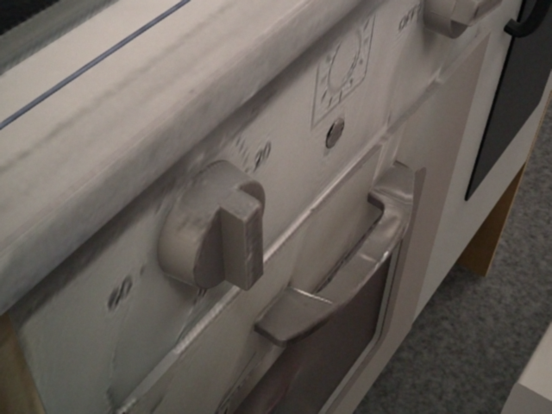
Determine the physical width of the oven knob at [224, 217]. Answer in a sentence. -> For the oven knob at [224, 217], the width is 3.0 centimeters.
If you measured from the camera, would the oven door at [325, 363] or the oven knob at [224, 217] be closer? Answer in a sentence. -> Depth-wise, of the oven door at [325, 363] and the oven knob at [224, 217], the nearer is the oven knob.
